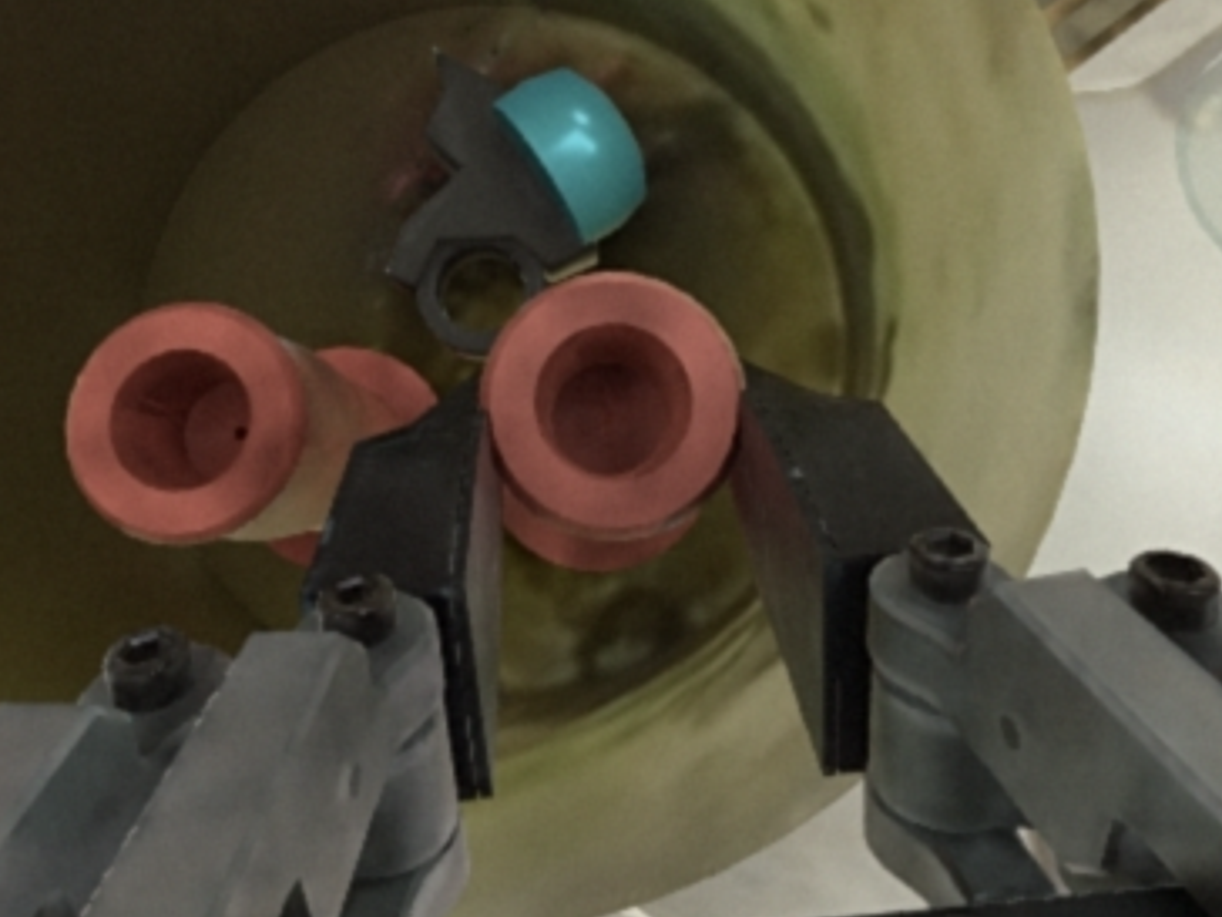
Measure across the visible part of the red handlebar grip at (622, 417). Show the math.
Actual size: about 2.6 cm
Edge pixels: (490, 441), (737, 398)
Apparent size = sqrt((737 - 490)^2 + (441 - 398)^2) = 251 px
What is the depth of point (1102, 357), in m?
0.21
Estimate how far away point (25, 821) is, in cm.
4.9
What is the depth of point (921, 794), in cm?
7.1
